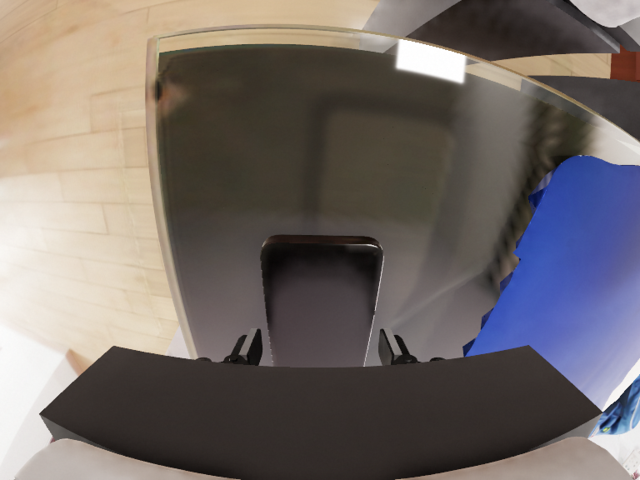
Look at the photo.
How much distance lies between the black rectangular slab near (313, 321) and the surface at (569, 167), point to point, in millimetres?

216

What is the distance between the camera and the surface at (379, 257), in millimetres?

175

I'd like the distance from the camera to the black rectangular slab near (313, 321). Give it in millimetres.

200

